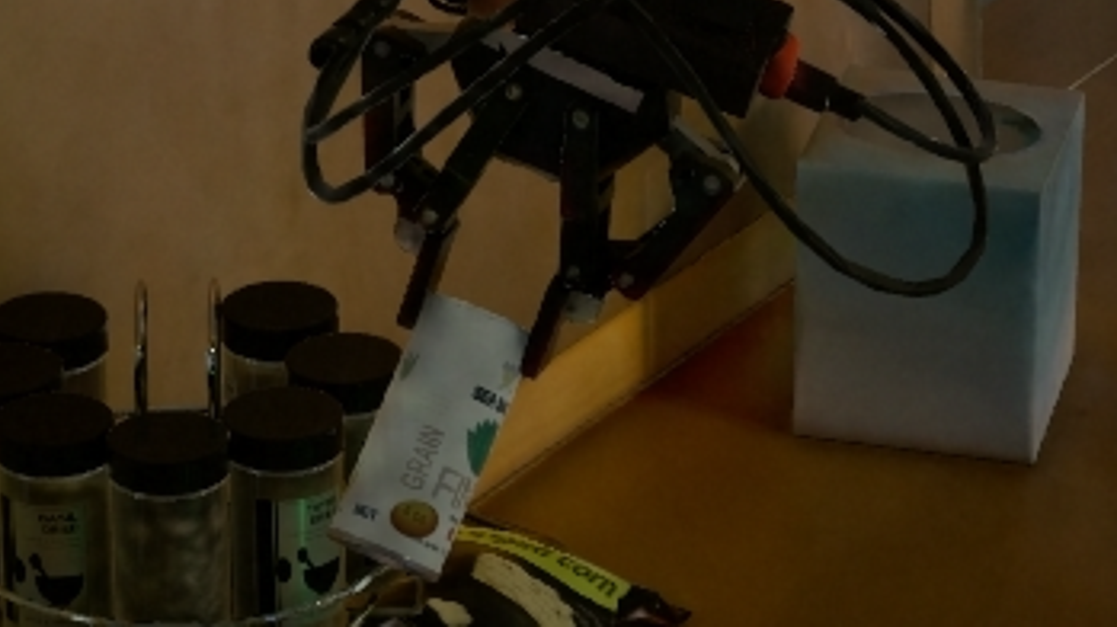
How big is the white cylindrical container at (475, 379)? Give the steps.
Physical span ≈ 9.3 cm
Edges: (379, 562), (484, 310)
Apparent span = √((484 − 379)² + (562 − 310)²) = 273 px
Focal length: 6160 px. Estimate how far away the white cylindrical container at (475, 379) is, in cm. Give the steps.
Distance from the camera = focal length × physical span / apparent span = 6160 × 9.3 / 273 = 209.8 cm
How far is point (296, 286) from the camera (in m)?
2.317
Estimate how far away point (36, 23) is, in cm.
233.4
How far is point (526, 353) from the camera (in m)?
2.105
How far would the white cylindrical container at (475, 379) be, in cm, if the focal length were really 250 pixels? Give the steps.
Distance from the camera = focal length × physical span / apparent span = 250 × 9.3 / 273 = 8.5 cm
